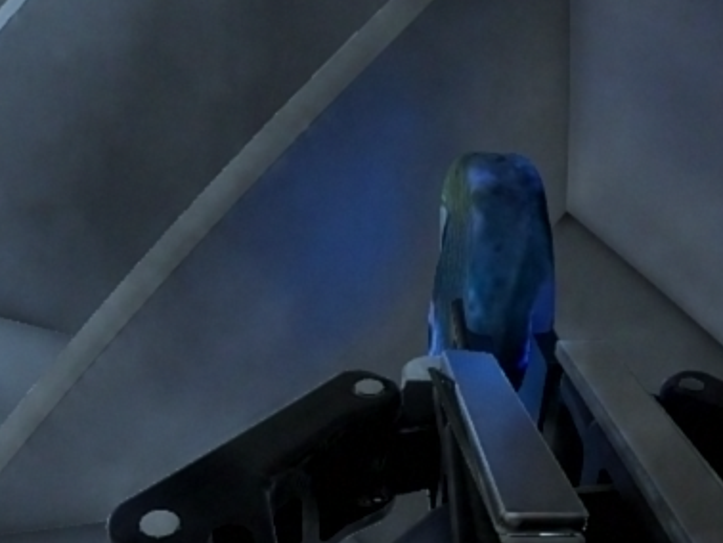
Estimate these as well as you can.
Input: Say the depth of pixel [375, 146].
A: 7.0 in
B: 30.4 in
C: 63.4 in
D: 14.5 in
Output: A
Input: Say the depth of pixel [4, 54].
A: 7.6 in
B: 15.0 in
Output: A
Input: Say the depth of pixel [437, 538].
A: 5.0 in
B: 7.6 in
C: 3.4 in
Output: C
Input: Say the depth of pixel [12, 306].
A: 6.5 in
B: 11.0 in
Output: B
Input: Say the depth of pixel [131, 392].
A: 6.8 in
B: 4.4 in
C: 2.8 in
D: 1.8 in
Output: A
